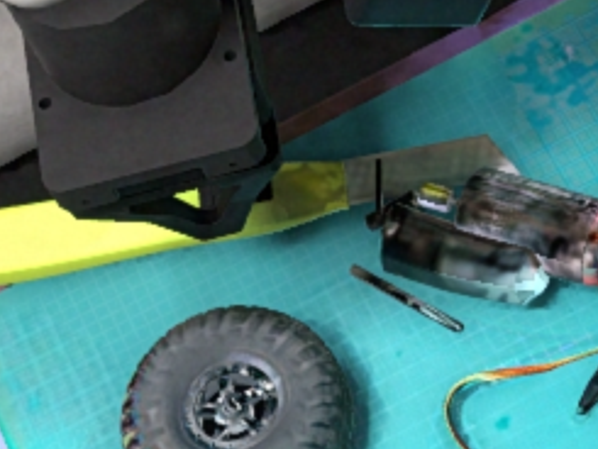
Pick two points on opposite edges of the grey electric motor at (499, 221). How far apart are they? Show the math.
Real span ≈ 4.3 cm
Opposite edges: (484, 299), (510, 173)
Span in the image = √((510 - 484)² + (299 - 173)²) = 129 px
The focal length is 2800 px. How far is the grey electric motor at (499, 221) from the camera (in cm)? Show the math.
Depth = focal length × real span / span in the image = 2800 × 4.3 / 129 = 93.3 cm
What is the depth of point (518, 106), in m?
0.972
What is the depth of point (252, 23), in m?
0.858
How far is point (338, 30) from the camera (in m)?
1.381
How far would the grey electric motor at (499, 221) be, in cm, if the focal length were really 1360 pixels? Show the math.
Depth = focal length × real span / span in the image = 1360 × 4.3 / 129 = 45.3 cm
